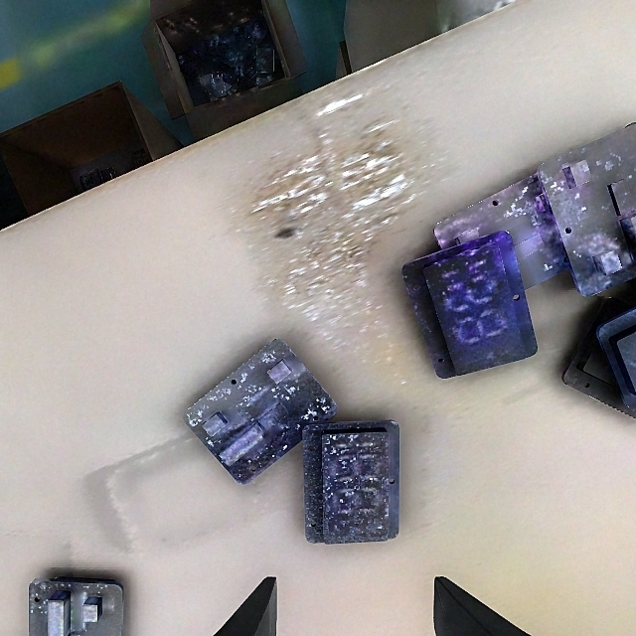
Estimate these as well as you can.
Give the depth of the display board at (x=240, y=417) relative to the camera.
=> 13 cm
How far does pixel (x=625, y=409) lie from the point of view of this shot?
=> 14 cm
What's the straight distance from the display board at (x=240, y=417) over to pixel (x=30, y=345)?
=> 8 cm
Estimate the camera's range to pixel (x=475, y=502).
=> 14 cm
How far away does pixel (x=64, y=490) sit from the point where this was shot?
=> 14 cm
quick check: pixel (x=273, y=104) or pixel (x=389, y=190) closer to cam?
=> Pixel (x=389, y=190)
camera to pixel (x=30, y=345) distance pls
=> 14 cm
